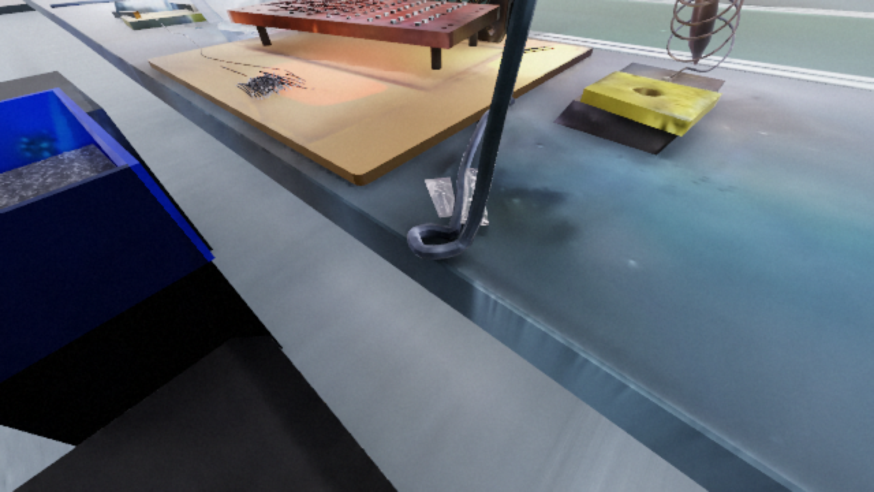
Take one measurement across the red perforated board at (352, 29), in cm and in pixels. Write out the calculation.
True size ≈ 32.4 cm
Edges: (231, 22), (477, 37)
Size in pixels = √((477 - 231)² + (37 - 22)²) = 246 px
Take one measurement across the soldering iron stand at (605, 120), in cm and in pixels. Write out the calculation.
True size ≈ 7.9 cm
Edges: (565, 107), (670, 142)
Size in pixels = √((670 - 565)² + (142 - 107)²) = 111 px
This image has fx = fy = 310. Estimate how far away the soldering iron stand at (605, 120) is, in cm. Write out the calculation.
Depth = focal length × true size / size in pixels = 310 × 7.9 / 111 = 22.1 cm
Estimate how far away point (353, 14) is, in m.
0.364
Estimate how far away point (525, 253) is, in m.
0.155
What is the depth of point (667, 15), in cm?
57.7
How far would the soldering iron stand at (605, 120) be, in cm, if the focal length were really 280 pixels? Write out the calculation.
Depth = focal length × true size / size in pixels = 280 × 7.9 / 111 = 19.9 cm
